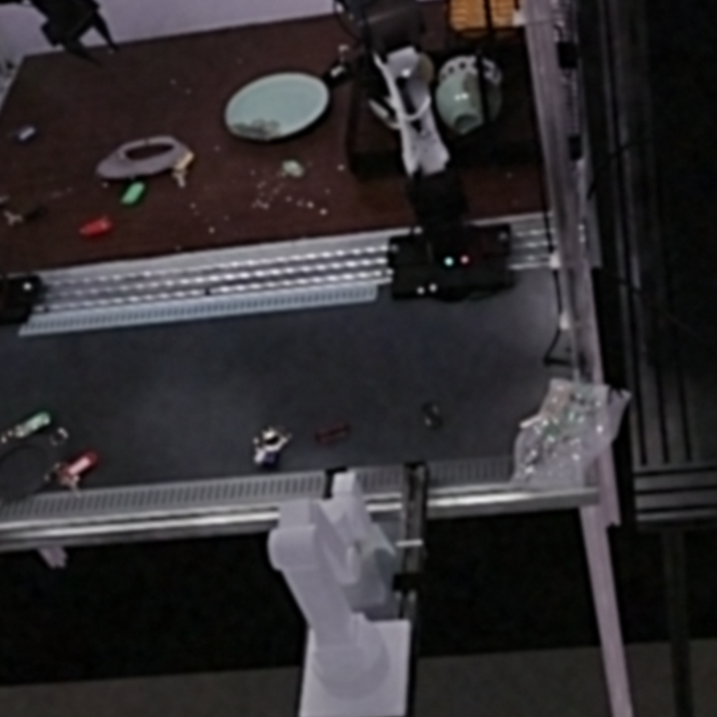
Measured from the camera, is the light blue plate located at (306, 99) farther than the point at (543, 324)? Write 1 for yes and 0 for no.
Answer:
1
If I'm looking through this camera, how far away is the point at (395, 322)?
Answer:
1.88 m from the camera.
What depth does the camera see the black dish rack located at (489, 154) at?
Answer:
I'd say 2.06 m.
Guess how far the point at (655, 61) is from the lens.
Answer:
Roughly 2.19 m from the viewpoint.
